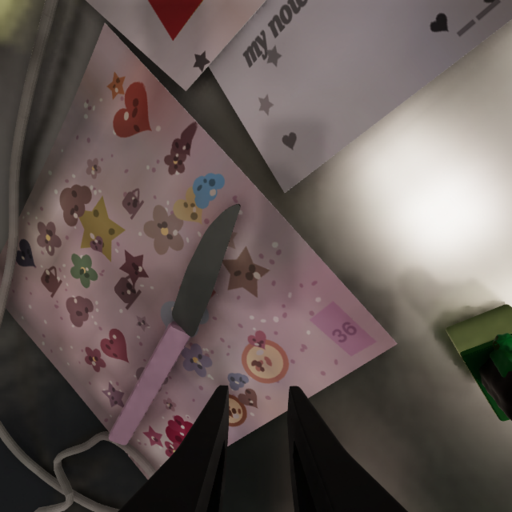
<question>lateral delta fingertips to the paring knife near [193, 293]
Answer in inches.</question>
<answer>1.4 in left.</answer>
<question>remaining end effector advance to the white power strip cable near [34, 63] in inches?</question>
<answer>5.4 in.</answer>
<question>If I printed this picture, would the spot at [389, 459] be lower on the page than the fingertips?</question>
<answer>Yes.</answer>
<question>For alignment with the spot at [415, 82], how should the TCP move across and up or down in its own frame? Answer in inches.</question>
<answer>2.6 in right, then 3.8 in up.</answer>
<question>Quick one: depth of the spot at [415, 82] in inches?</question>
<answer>5.4 in.</answer>
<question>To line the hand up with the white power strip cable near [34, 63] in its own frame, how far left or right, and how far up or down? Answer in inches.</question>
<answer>5.0 in left, then 4.4 in up.</answer>
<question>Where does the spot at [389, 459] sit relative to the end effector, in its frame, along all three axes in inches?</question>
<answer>2.8 in right, then 3.5 in down, then 1.7 in forward.</answer>
